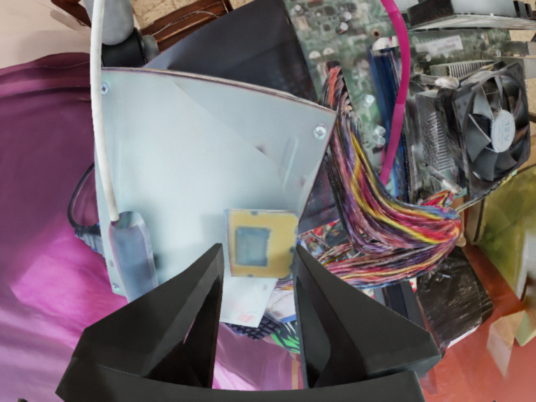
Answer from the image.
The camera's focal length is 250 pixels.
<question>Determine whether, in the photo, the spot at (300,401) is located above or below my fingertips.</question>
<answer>Below</answer>
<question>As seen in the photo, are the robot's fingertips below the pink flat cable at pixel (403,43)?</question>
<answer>Yes</answer>
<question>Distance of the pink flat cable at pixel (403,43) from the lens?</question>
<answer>0.100m</answer>
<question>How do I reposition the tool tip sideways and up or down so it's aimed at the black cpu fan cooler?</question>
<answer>Right: 0.138m; up: 0.054m</answer>
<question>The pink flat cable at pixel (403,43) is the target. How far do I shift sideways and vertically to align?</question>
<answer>Right: 0.078m; up: 0.102m</answer>
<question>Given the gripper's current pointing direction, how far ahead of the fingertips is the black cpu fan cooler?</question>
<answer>0.030m</answer>
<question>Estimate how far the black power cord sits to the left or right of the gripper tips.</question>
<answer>Left: 0.152m</answer>
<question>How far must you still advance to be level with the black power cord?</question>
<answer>0.046m</answer>
